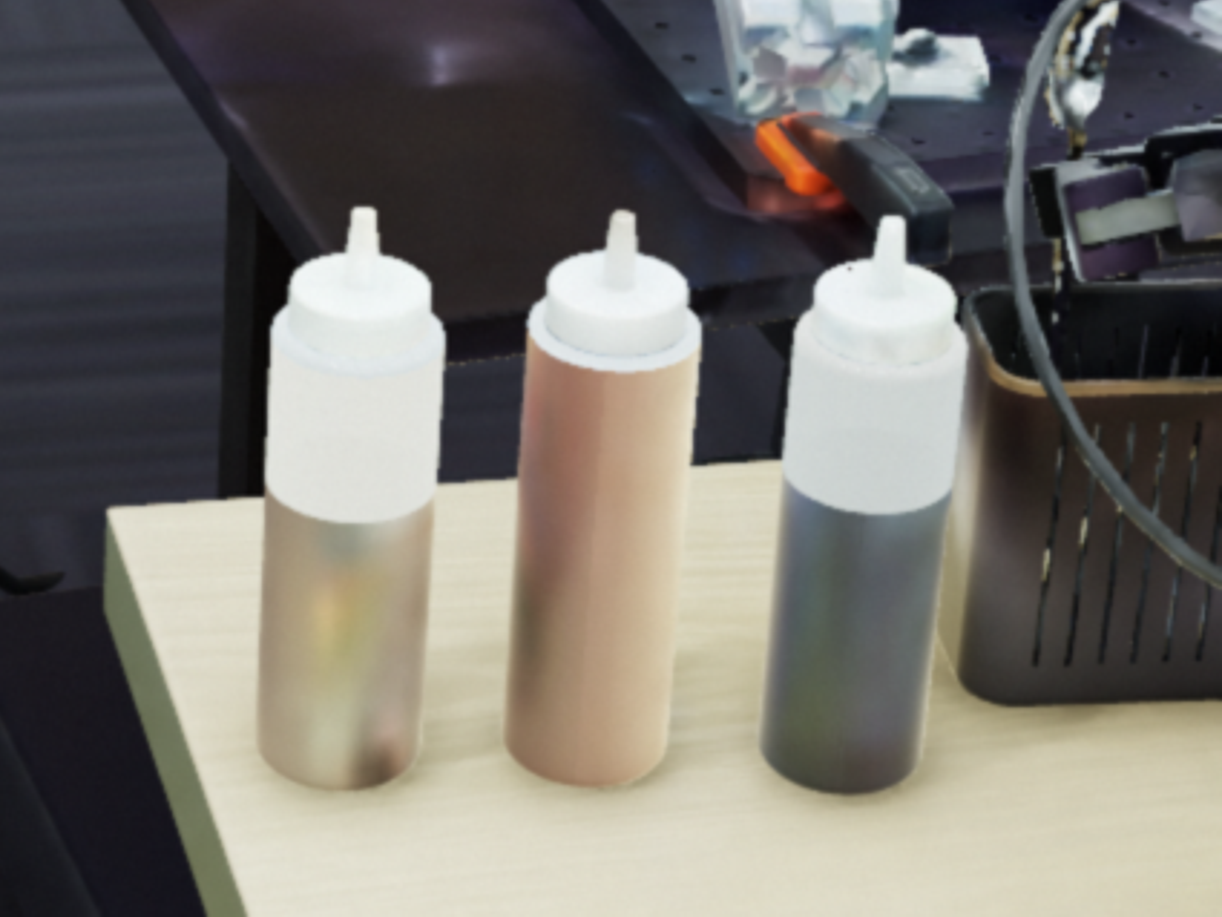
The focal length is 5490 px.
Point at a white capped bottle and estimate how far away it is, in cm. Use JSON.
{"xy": [564, 671], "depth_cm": 155.0}
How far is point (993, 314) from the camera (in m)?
1.613
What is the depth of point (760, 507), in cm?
171.4
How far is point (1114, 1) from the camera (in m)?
1.561
